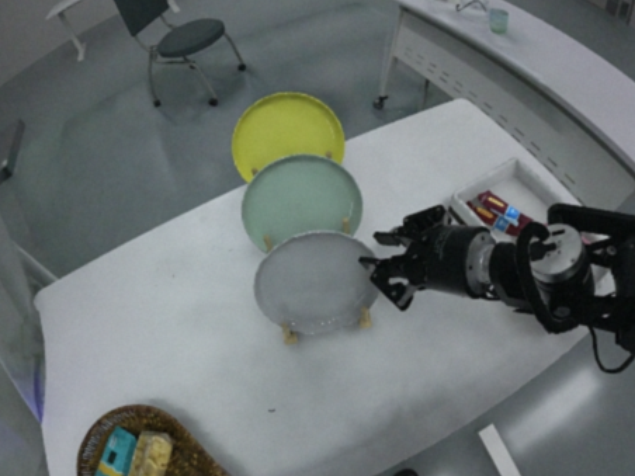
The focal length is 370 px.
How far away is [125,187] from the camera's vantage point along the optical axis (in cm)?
193.9

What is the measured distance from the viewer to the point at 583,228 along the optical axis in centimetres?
28.5

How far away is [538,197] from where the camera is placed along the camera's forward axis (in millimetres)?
668

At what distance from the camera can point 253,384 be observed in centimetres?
54.9

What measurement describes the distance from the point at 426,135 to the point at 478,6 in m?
0.836

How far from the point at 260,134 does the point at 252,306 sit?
293 millimetres

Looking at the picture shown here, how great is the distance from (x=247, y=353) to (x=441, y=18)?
1232 millimetres

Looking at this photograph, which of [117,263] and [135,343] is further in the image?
[117,263]

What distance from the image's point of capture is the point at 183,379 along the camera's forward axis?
56.3cm

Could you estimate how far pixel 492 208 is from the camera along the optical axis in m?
0.644

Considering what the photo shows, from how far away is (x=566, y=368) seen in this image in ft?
3.655

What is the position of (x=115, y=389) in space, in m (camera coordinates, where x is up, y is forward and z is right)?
(-0.273, 0.560, -0.360)

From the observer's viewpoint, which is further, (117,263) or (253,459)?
(117,263)

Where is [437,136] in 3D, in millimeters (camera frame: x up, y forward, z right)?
(233, 808, 278)

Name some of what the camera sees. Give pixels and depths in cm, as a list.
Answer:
- chair (204,37): 189.5 cm
- grey plate (312,298): 54.4 cm

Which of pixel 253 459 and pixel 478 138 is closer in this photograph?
pixel 253 459

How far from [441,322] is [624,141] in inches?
28.52

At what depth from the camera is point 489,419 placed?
1071mm
